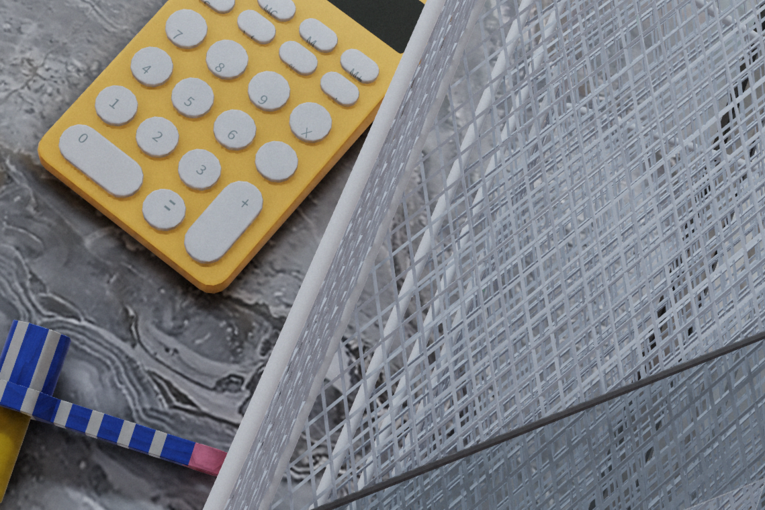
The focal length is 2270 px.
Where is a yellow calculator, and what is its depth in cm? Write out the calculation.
Pixel: (246, 138)
Opposite edges: (159, 10), (335, 163)
Span in pixels = sqrt((335 - 159)^2 + (163 - 10)^2) = 233 px
Physical span: about 8.6 cm
Depth = focal length * physical span / span in pixels = 2270 * 8.6 / 233 = 83.8 cm
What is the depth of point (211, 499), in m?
0.339
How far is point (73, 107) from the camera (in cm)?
81.0
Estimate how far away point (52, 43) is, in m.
0.831
